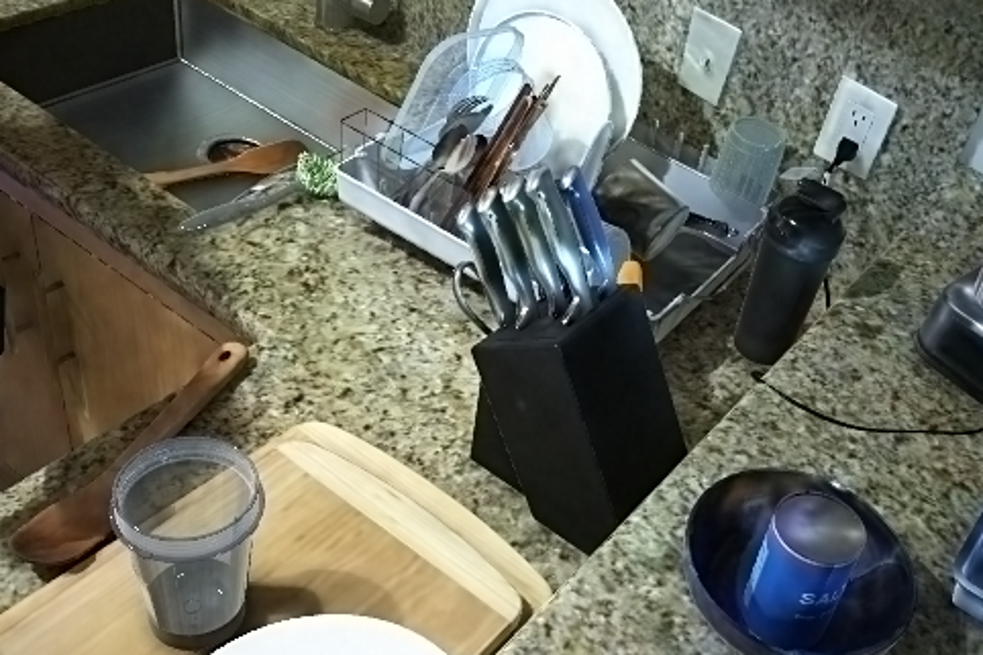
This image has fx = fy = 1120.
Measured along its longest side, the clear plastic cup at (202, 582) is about 0.168 meters.
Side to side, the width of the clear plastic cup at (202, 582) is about 0.099 meters.
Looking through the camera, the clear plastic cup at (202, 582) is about 0.813 meters away.
